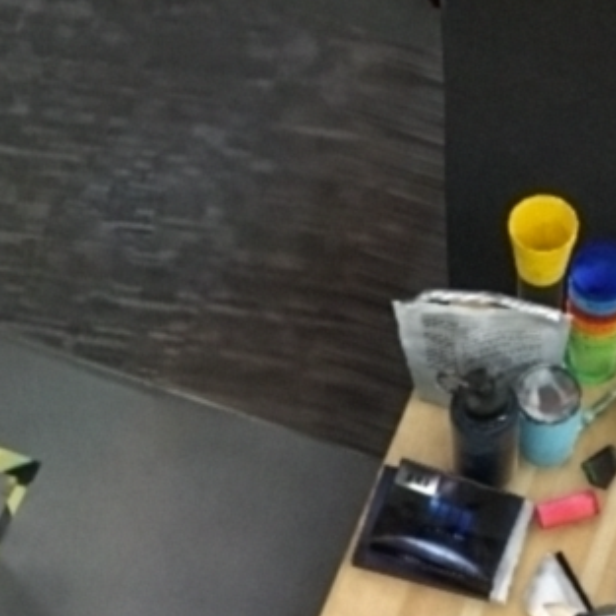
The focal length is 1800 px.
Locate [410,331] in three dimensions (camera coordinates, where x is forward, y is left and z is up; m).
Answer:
(2.349, -0.133, -0.031)

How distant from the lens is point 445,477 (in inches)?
94.16

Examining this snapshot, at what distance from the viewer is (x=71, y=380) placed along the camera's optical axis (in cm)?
376.3

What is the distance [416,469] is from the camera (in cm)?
240.2

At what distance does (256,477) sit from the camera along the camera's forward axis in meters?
3.61

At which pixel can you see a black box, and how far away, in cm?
[443, 526], 235.5 cm

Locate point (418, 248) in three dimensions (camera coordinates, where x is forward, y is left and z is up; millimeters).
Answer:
(3858, -235, 126)

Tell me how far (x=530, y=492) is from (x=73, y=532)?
4.569ft

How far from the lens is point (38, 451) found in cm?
368.3

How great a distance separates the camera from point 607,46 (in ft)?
8.00

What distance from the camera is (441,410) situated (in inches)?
98.82

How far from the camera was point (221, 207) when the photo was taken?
3.96 m

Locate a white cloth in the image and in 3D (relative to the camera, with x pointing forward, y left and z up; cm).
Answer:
(555,593), at (234.5, -32.6, -37.5)
